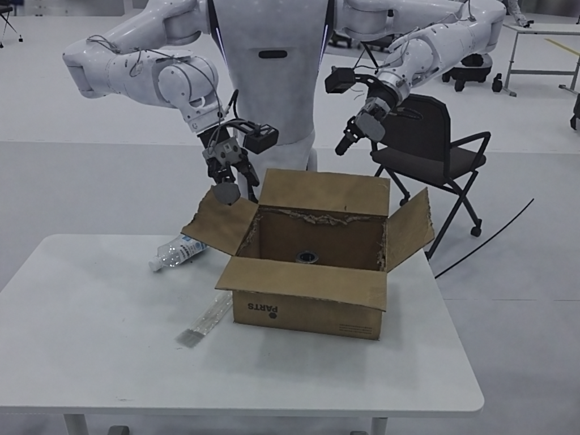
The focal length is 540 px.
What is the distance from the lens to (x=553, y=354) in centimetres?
213.9

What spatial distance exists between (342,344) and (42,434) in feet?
3.910

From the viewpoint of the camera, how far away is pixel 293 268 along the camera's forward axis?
1.019 metres

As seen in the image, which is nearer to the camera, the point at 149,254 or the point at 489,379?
the point at 149,254

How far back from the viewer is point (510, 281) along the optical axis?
2.593 metres

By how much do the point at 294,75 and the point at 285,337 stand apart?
667mm

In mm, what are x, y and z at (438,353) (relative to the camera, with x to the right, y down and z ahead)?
(291, 267, 1060)

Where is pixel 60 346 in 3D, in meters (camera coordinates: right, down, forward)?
(-0.452, 0.255, 1.064)

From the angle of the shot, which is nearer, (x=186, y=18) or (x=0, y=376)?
(x=0, y=376)

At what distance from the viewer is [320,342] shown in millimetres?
1084

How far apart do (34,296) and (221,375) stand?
19.81 inches

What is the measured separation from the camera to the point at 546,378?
2.023 meters

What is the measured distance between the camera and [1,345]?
106.4 cm

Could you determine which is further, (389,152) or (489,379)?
(389,152)

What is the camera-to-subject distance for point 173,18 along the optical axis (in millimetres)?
1332

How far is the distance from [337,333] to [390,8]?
2.633ft

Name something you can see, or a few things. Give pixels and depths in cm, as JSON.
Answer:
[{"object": "brown cardboard box", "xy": [298, 203], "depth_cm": 125.2}]

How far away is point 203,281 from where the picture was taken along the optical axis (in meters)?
1.267
